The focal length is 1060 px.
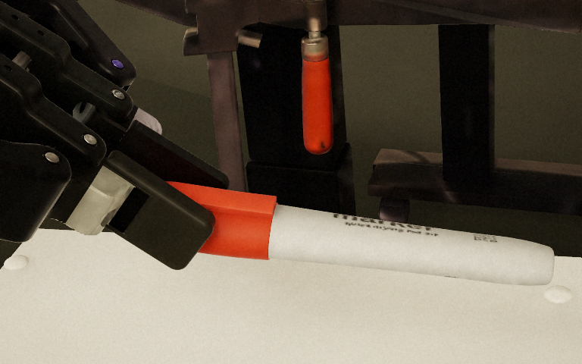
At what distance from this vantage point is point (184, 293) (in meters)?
0.559

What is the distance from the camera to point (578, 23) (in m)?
0.740

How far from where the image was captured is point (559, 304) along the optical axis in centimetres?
52.4

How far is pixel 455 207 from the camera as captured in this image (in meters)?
1.822

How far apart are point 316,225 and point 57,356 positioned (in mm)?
242

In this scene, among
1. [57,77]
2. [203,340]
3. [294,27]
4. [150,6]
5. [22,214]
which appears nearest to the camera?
[22,214]

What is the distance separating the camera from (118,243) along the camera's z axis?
0.611 metres

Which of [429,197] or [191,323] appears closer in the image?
[191,323]

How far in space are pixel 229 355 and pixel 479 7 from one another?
363 millimetres

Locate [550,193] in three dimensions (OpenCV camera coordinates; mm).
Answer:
(402, 18, 1639)

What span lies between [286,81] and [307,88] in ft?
0.212

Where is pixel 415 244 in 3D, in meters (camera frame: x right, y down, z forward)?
(0.038, 0.019, 0.319)

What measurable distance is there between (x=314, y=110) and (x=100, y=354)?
31.5 centimetres

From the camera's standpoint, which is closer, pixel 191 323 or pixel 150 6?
pixel 191 323

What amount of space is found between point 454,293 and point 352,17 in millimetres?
311

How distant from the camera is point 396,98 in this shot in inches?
88.42

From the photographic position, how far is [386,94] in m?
2.267

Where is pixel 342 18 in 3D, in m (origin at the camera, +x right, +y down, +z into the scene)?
(0.038, -0.122, 0.793)

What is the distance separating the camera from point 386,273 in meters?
0.561

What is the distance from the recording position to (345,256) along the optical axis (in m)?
0.321

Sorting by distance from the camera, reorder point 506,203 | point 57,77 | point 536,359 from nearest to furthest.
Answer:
point 57,77, point 536,359, point 506,203

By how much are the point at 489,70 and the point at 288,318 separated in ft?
3.661

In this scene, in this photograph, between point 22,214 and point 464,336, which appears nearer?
point 22,214
